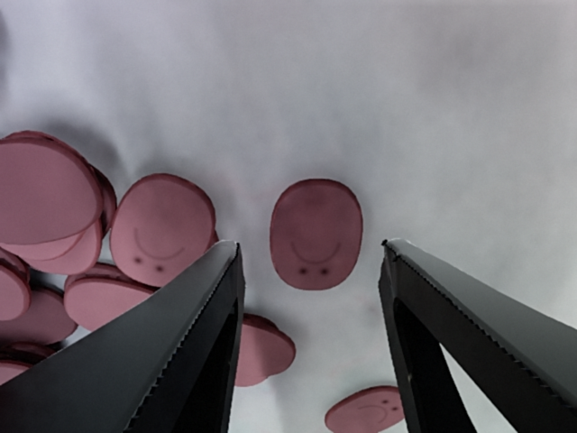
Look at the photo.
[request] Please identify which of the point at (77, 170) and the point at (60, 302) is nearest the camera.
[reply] The point at (77, 170)
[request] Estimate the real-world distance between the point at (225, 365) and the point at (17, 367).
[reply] Roughly 8.1 cm
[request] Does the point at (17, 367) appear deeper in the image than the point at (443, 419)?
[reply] Yes
